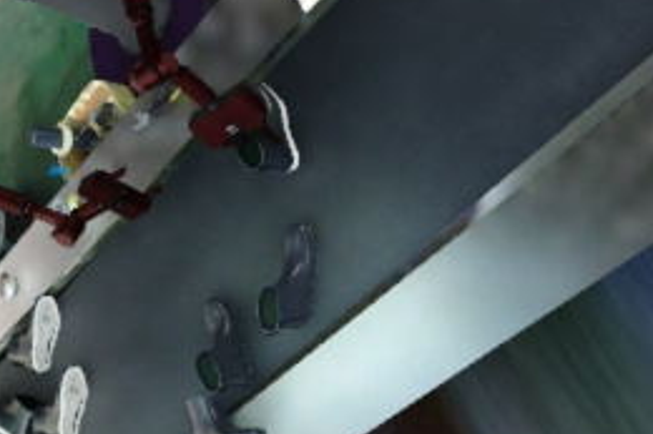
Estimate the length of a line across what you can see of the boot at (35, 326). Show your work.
Physical size ~ 24.0 cm
Edges: (26, 366), (44, 293)
Size in the image = sqrt((44 - 26)**2 + (366 - 293)**2) = 75 px
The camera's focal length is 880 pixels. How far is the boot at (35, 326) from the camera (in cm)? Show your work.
Distance = focal length * physical size / size in the image = 880 * 24.0 / 75 = 281.6 cm
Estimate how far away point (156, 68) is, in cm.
182.9
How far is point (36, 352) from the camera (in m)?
2.658
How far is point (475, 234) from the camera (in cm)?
176.0
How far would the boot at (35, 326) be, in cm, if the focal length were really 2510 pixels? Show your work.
Distance = focal length * physical size / size in the image = 2510 * 24.0 / 75 = 803.2 cm
